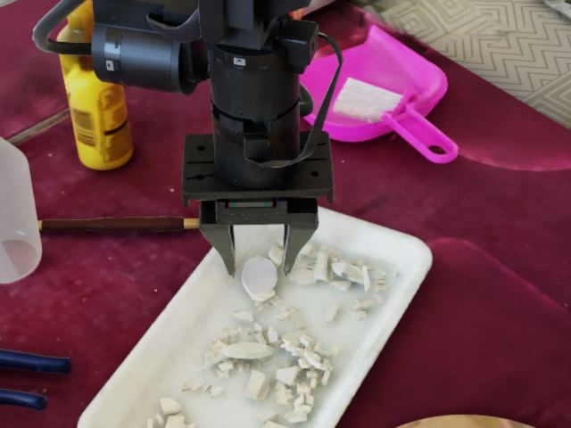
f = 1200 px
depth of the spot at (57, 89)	108.6 centimetres
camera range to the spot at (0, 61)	112.1 centimetres
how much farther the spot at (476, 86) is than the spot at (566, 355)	24.4 centimetres
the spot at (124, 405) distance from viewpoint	79.5 centimetres
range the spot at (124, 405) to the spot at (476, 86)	46.8 centimetres
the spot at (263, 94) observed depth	73.9 centimetres
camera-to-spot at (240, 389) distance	81.4 centimetres
